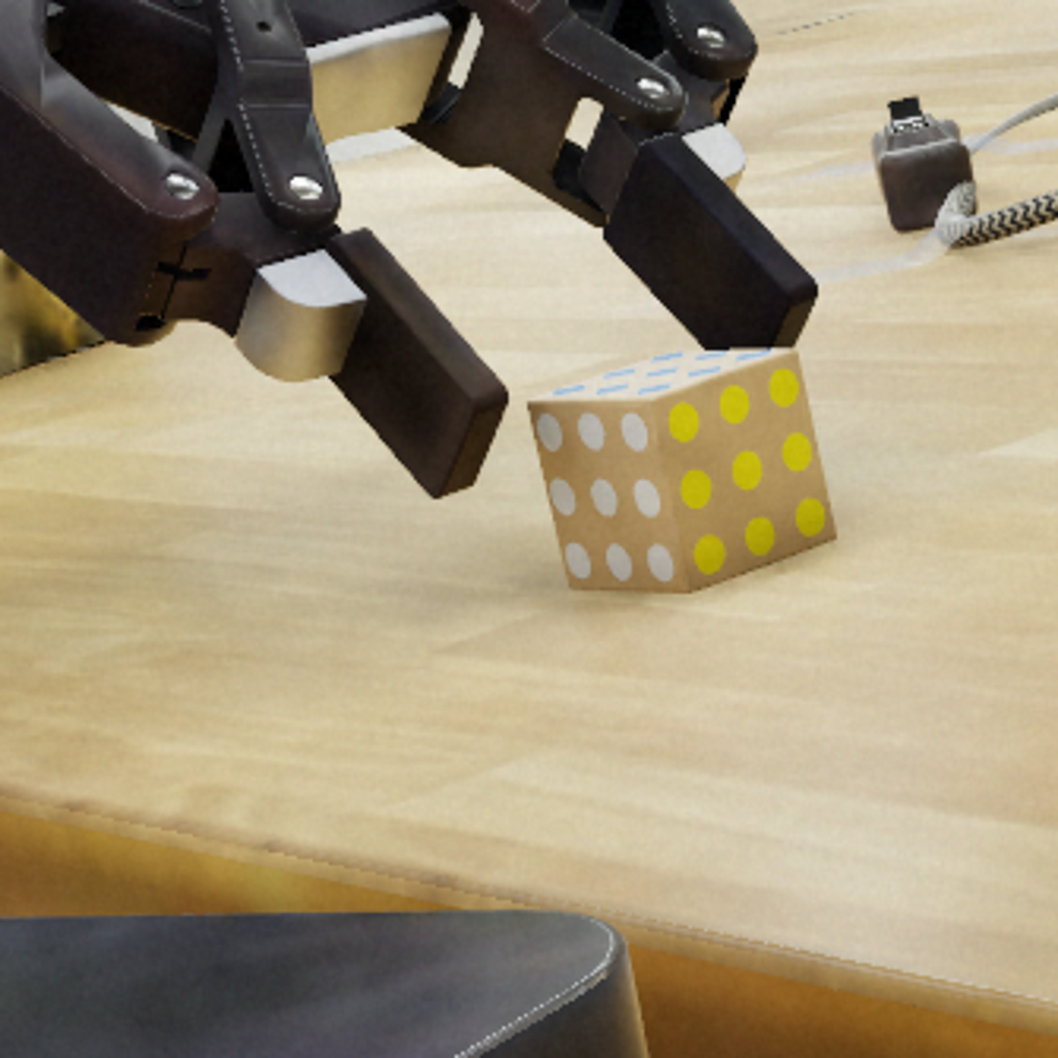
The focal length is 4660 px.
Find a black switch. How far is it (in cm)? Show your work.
Pixel: (901, 156)
Opposite edges: (878, 183), (971, 160)
Size in pixels = sqrt((971 - 878)**2 + (183 - 160)**2) = 96 px
True size ~ 2.1 cm
Distance from the camera = focal length * true size / size in pixels = 4660 * 2.1 / 96 = 101.9 cm
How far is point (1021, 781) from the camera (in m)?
0.542
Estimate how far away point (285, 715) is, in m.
0.657
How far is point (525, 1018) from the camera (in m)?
0.368
